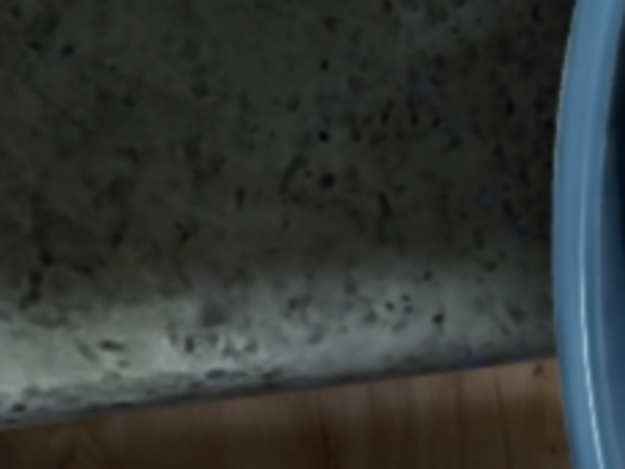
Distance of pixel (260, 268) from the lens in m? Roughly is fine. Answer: 0.27 metres.
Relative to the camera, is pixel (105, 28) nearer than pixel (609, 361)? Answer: No.
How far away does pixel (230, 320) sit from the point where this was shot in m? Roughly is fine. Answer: 0.27 metres.
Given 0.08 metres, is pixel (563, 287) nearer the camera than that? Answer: No.
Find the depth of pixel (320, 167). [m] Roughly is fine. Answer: 0.27 metres.
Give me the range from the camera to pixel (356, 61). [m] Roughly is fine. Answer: 0.27 metres.
